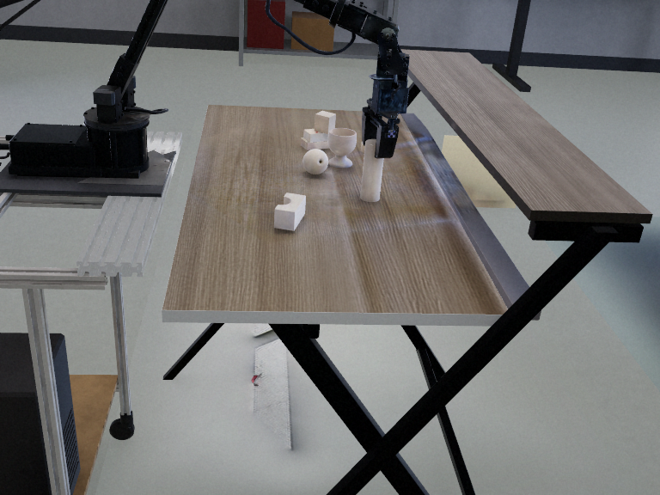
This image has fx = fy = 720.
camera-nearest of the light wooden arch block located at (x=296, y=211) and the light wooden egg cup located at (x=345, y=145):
light wooden arch block
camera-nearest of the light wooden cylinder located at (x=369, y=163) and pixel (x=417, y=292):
pixel (x=417, y=292)
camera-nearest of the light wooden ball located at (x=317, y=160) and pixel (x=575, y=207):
pixel (x=575, y=207)
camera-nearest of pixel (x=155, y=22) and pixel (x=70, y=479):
pixel (x=155, y=22)
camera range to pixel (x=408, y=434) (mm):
889
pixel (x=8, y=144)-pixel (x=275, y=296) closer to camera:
pixel (x=275, y=296)
